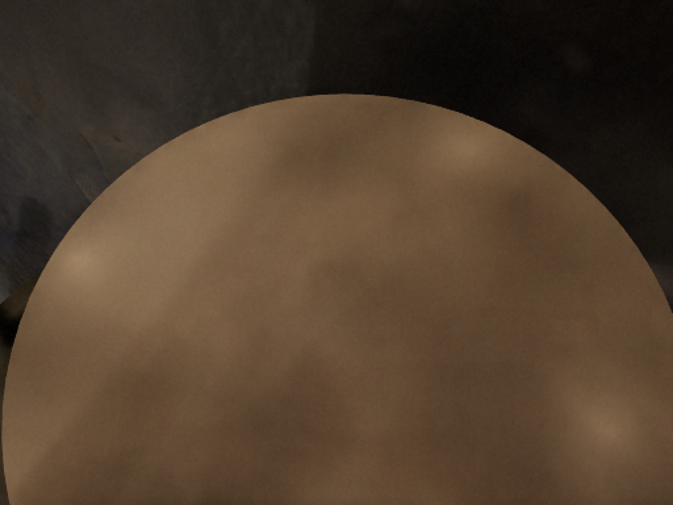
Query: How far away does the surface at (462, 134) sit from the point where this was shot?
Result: 11 cm.
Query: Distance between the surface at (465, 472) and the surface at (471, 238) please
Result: 4 cm.
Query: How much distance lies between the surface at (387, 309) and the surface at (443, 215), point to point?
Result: 2 cm.
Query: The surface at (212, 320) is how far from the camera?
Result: 9 cm.
